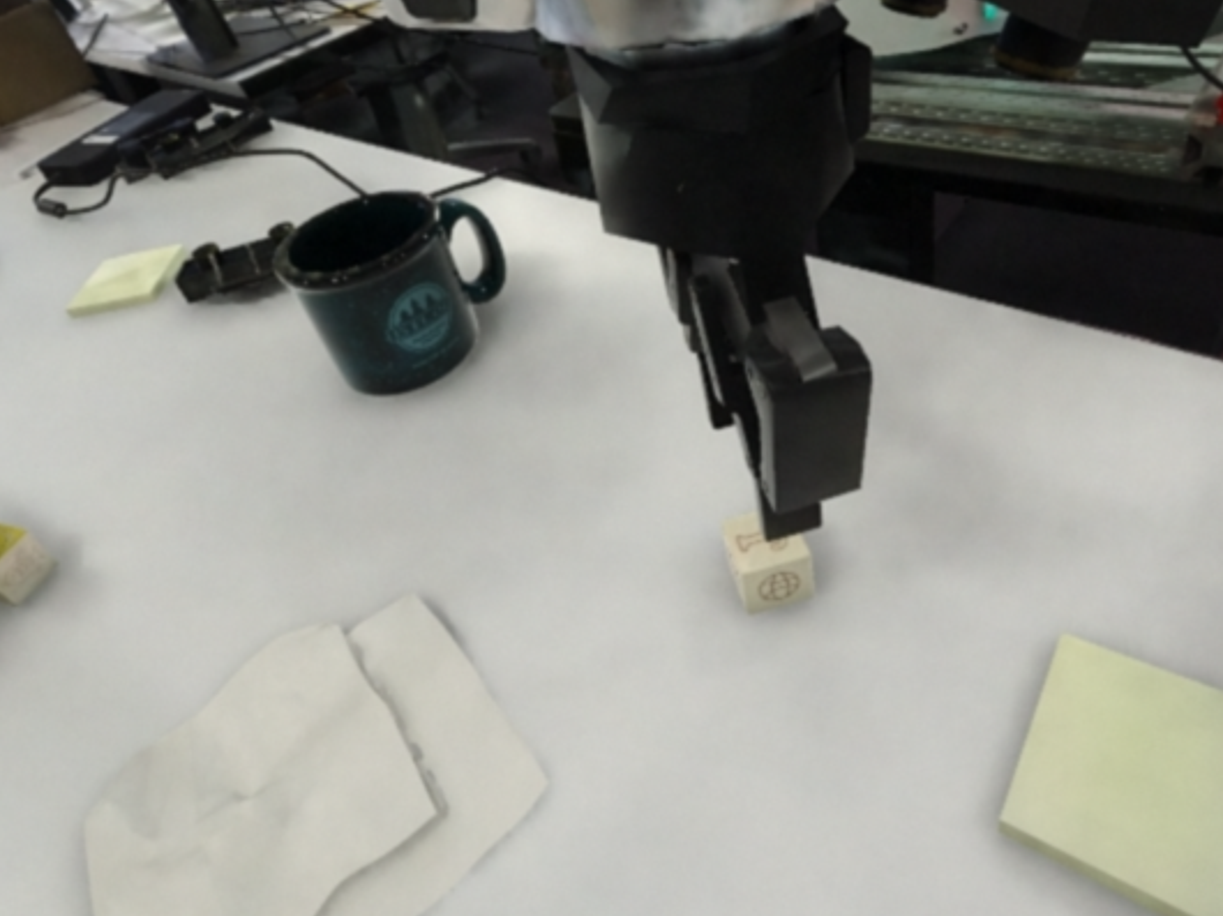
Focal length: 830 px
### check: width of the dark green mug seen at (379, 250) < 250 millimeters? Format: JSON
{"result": true}

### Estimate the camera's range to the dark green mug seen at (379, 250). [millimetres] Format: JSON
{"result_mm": 553}

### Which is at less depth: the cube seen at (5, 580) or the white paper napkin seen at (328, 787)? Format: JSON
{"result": "white paper napkin"}

